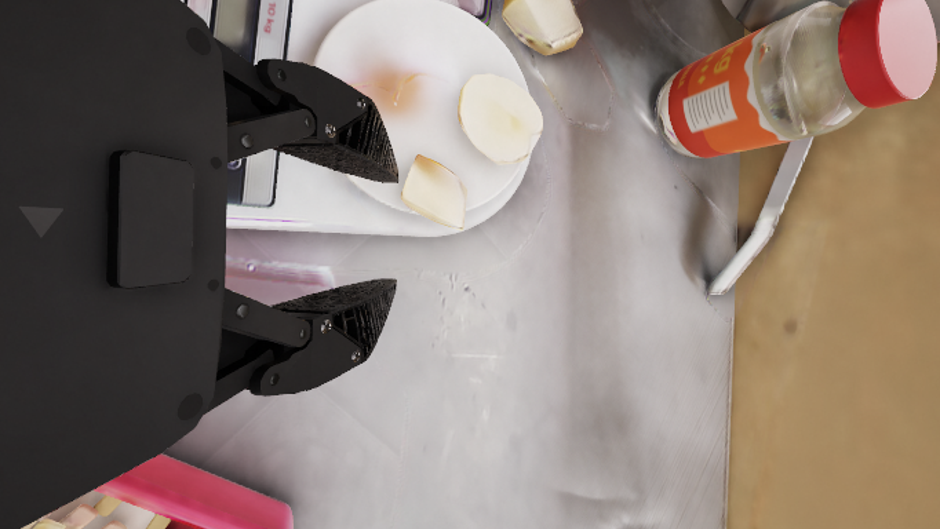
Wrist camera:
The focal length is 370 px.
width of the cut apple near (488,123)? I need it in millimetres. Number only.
61

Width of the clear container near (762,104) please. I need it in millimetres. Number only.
89

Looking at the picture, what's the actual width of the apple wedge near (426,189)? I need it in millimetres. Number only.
40

